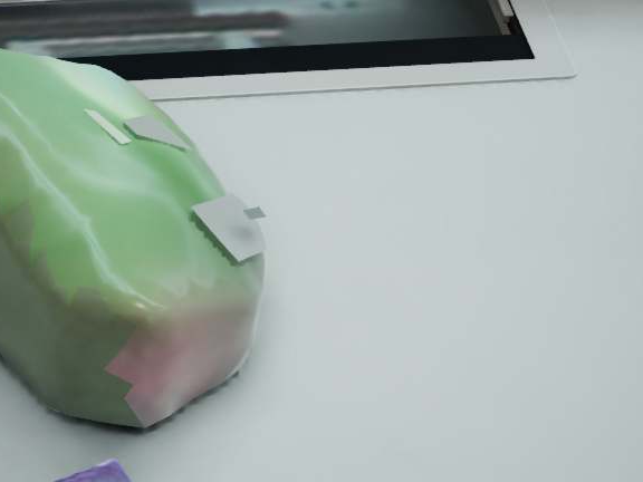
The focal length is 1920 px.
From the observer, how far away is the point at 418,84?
73.1 cm

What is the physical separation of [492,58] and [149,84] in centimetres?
13.5

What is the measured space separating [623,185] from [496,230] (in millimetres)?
55

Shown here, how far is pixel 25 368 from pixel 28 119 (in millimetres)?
76

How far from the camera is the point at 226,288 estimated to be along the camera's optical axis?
1.882 feet

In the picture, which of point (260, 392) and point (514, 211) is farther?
point (514, 211)

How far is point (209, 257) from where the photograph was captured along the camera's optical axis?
0.579 metres

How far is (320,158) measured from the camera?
692 mm

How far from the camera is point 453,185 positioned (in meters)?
0.682

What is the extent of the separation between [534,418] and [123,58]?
24.5cm

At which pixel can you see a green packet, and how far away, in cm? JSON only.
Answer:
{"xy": [56, 235], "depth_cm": 56.1}

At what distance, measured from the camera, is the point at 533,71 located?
0.740 metres

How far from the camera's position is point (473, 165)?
692 millimetres

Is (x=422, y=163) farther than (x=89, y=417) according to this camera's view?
Yes

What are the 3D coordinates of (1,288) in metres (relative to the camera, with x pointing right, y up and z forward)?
(-0.097, -0.014, 0.580)

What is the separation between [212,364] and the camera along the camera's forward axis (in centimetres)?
58.1

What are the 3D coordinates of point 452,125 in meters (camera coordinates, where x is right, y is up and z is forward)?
(0.049, 0.043, 0.712)
